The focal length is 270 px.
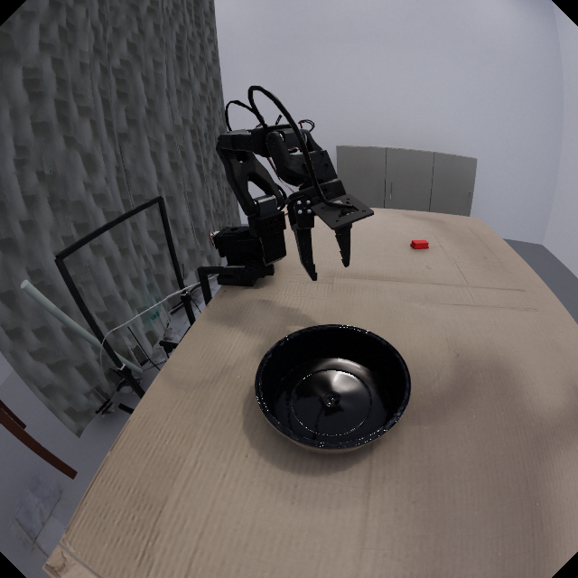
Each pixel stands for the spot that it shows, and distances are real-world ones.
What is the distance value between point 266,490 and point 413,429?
0.15 m

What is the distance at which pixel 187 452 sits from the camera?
21.1cm

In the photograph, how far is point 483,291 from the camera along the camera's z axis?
1.258 feet

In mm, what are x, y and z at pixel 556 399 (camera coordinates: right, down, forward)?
(323, 133, 188)

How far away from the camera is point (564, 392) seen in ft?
0.63

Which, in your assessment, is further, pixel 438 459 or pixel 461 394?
pixel 461 394

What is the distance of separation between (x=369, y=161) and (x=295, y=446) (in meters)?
2.15

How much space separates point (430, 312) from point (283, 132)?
0.31 m

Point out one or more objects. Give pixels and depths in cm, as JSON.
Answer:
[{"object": "black round container", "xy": [357, 405], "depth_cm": 24.5}]

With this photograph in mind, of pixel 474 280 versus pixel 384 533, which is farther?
pixel 474 280

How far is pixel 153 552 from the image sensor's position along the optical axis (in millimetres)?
123

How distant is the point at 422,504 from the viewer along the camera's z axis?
151 millimetres

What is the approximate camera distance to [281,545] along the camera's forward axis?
13.8 centimetres

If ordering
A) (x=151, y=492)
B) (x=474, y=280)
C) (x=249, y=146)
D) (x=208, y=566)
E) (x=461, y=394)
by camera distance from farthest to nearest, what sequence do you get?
(x=474, y=280)
(x=249, y=146)
(x=461, y=394)
(x=151, y=492)
(x=208, y=566)

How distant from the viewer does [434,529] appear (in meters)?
0.13

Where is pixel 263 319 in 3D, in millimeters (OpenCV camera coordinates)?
(-36, 43, 376)

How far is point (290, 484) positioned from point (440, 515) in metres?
0.13

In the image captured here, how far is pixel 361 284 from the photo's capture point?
0.43 meters
